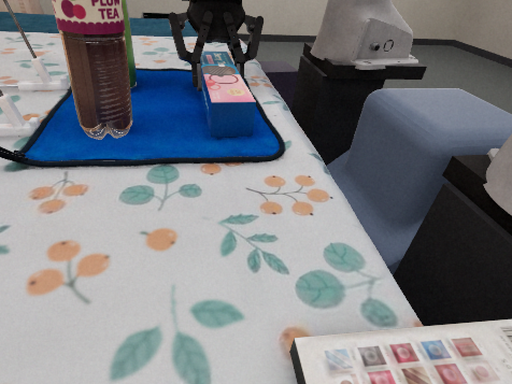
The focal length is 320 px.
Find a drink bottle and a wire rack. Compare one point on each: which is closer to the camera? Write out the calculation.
Drink bottle: pixel (84, 36), depth ≈ 30.0 cm
Wire rack: pixel (14, 114), depth ≈ 36.0 cm
Comparison: 30.0 < 36.0
Closer: drink bottle
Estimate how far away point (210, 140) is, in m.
0.391
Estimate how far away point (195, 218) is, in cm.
28.4
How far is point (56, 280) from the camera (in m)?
0.225
